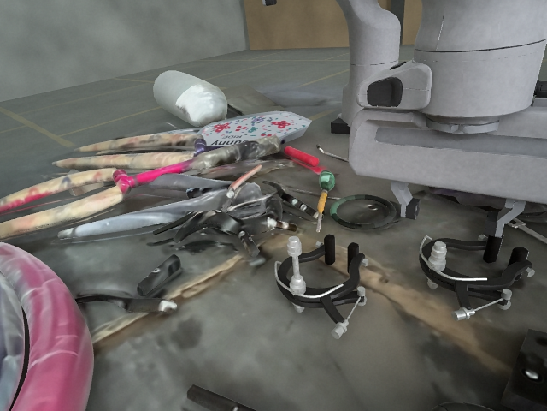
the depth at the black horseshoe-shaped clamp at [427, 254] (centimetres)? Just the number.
39.7
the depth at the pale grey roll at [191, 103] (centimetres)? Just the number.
95.8
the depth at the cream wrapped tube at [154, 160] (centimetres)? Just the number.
71.0
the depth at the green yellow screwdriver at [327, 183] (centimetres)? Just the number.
59.6
